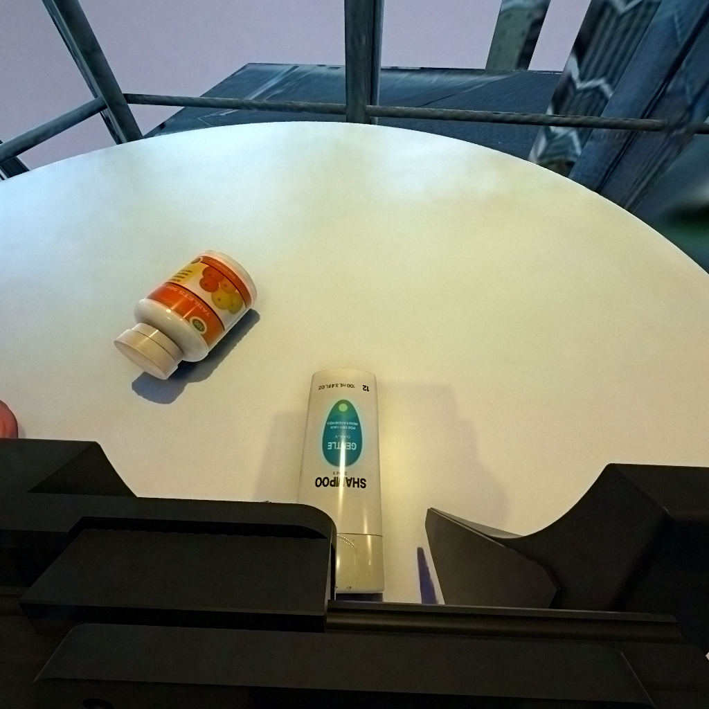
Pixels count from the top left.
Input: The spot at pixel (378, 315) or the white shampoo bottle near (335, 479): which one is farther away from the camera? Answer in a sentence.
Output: Of the spot at pixel (378, 315) and the white shampoo bottle near (335, 479), the one with the larger depth is the spot at pixel (378, 315).
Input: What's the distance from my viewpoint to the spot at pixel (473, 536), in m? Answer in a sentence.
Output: In this image, the depth of the spot at pixel (473, 536) is roughly 0.095 m.
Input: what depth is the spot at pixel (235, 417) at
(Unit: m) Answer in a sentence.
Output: Looking through the camera, the spot at pixel (235, 417) is about 0.214 m away.
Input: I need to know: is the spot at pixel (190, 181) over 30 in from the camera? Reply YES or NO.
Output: NO
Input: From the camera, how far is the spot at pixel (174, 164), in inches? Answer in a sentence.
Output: From the lens, the spot at pixel (174, 164) is about 18.5 in away.
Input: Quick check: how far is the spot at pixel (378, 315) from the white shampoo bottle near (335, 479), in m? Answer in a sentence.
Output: In the real scene, the spot at pixel (378, 315) and the white shampoo bottle near (335, 479) are separated by 0.155 m, point to point.
